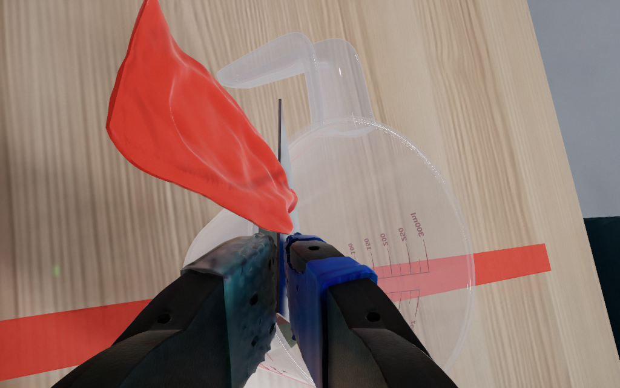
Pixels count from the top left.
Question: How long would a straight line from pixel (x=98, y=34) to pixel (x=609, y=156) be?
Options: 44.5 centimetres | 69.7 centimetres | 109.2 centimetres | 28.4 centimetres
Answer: 109.2 centimetres

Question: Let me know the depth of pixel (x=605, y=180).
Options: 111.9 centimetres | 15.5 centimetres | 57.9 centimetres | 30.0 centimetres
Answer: 111.9 centimetres

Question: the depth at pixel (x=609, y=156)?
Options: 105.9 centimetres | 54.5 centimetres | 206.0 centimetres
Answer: 105.9 centimetres

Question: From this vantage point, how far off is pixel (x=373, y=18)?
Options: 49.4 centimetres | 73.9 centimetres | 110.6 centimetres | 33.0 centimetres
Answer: 33.0 centimetres

